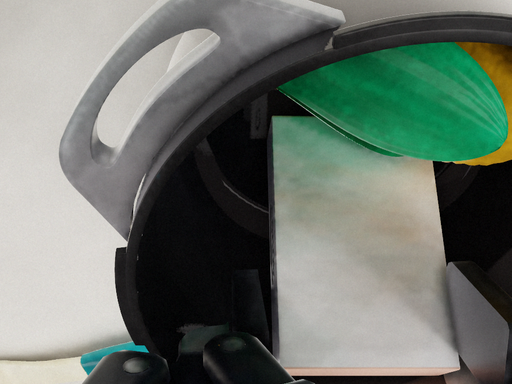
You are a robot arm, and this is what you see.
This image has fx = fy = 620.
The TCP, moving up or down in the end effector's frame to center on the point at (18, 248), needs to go 1.5 cm down.
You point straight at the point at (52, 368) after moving 11.0 cm to the left and 7.6 cm down.
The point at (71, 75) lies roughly 11.1 cm from the fingertips.
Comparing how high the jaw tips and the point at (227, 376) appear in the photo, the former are higher.
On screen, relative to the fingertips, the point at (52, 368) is lower.
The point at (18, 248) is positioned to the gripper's left.
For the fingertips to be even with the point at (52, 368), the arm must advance 8.5 cm.
